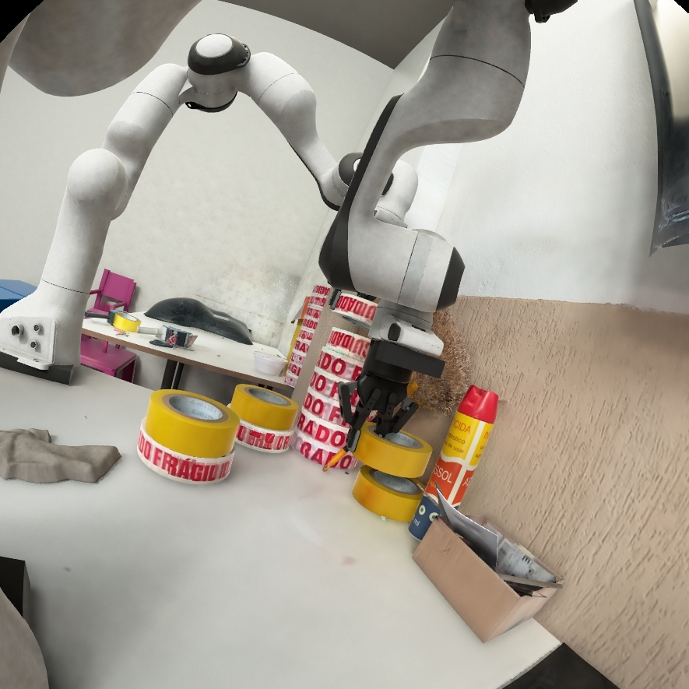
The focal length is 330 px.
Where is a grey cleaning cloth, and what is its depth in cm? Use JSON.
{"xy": [50, 464], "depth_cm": 22.4}
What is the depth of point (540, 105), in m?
0.508
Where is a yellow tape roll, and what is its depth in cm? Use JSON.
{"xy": [394, 457], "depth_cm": 46.5}
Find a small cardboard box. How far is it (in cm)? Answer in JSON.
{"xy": [475, 585], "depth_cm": 28.2}
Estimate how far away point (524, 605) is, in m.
0.243
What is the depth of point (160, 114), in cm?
41.9
